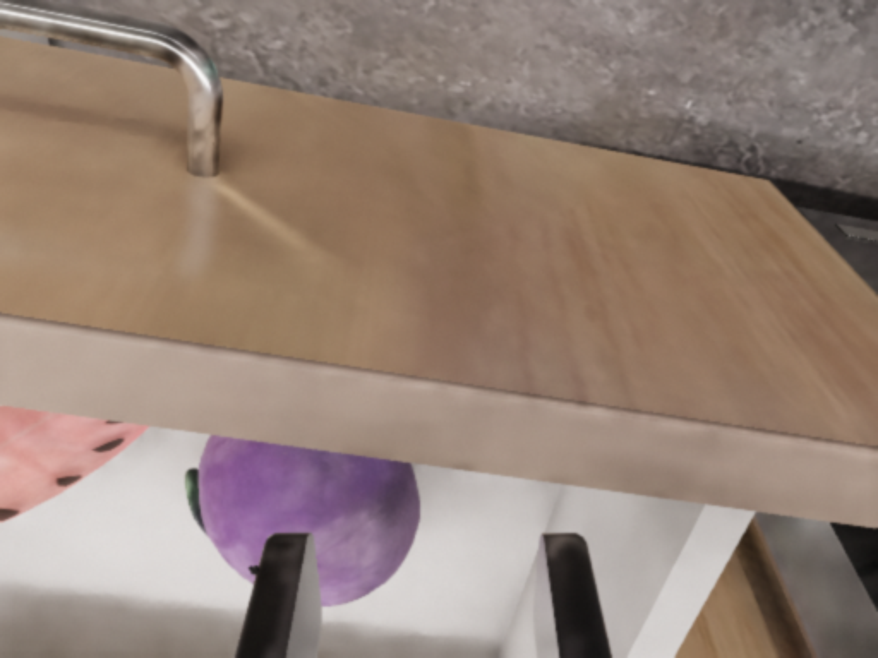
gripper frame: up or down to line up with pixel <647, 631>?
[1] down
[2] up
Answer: 1
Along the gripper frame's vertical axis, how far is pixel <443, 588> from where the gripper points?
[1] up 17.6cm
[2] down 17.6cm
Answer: 2
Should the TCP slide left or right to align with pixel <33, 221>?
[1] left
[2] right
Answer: 1
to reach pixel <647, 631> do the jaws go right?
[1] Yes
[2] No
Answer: 1
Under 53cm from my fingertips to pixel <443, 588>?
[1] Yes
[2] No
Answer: 1
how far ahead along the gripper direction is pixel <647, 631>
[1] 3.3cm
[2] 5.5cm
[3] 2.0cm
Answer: 2
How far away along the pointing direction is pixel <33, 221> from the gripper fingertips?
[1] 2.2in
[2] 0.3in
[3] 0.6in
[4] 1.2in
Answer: 1
